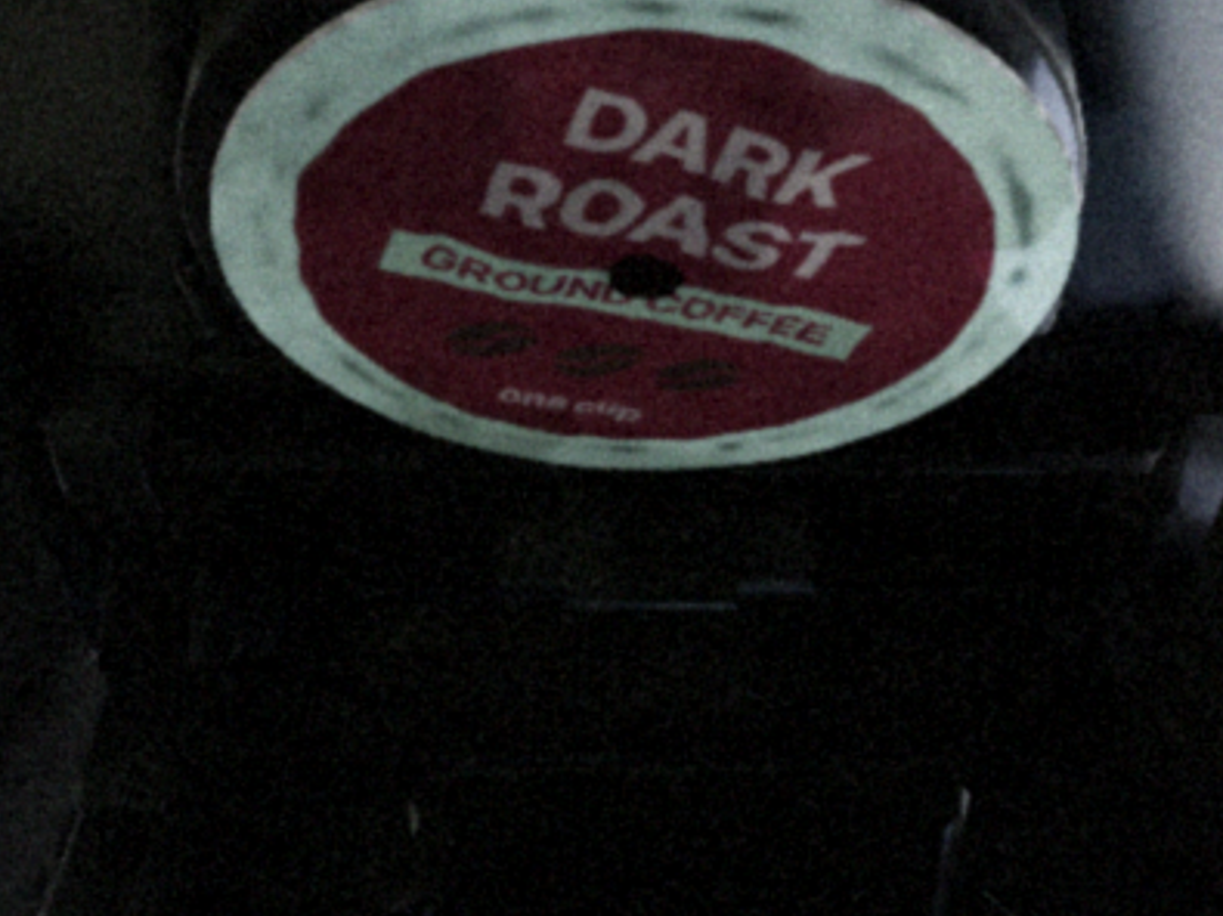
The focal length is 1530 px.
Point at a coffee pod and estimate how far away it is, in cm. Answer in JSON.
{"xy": [577, 202], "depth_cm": 8.5}
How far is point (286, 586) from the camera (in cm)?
14.9
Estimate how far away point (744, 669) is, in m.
0.147
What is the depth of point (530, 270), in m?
0.090
